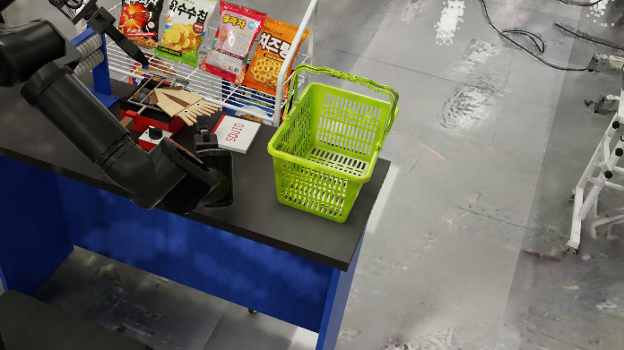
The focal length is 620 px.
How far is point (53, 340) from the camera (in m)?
1.949
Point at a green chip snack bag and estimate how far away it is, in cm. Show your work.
Pixel: (184, 29)
Edge pixels: (166, 21), (205, 33)
Size in pixels = sqrt((205 - 166)^2 + (33 - 21)^2) = 41 px
Real size: about 13.4 cm
Distance = focal length * real size / size in pixels = 620 * 13.4 / 41 = 202.6 cm
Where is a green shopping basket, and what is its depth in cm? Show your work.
Pixel: (355, 183)
Edge pixels: (304, 210), (352, 75)
Size in pixels = sqrt((352 - 304)^2 + (210 - 75)^2) = 143 px
Real size: about 35.0 cm
Distance = focal length * real size / size in pixels = 620 * 35.0 / 143 = 151.7 cm
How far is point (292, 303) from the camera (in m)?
2.282
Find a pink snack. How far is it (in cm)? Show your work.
Pixel: (246, 23)
Edge pixels: (218, 76), (243, 6)
Size in pixels = sqrt((243 - 218)^2 + (76 - 6)^2) = 74 px
Real size: about 22.9 cm
Distance = focal length * real size / size in pixels = 620 * 22.9 / 74 = 191.9 cm
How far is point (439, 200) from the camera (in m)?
3.066
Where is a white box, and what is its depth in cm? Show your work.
Pixel: (232, 135)
Edge pixels: (213, 128), (253, 138)
Size in pixels = sqrt((253 - 213)^2 + (138 - 128)^2) = 41 px
Real size: about 12.0 cm
Distance = focal length * real size / size in pixels = 620 * 12.0 / 41 = 181.5 cm
